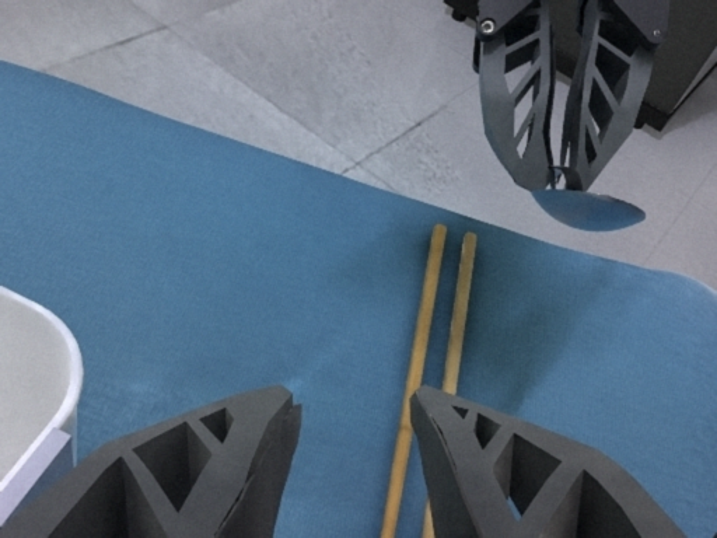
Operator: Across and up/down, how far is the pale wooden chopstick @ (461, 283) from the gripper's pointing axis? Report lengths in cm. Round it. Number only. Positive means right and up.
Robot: [5, -6]
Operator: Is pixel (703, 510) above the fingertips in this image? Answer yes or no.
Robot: No
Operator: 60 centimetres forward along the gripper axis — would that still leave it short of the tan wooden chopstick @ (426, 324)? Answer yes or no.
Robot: No
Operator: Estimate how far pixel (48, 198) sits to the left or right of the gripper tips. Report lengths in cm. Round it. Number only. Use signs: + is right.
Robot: -17
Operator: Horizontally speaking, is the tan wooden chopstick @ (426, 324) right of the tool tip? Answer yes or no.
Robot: Yes
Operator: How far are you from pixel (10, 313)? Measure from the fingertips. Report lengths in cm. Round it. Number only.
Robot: 12
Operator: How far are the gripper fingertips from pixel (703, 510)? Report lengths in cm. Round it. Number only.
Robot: 29
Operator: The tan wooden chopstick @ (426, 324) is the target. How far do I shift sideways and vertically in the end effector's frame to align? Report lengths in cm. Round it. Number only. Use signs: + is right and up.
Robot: [3, -8]
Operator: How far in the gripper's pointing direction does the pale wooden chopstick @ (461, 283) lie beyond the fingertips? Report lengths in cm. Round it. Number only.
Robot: 27
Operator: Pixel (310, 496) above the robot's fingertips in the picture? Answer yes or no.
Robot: No
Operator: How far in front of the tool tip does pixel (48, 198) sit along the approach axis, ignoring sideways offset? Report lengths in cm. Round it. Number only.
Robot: 26
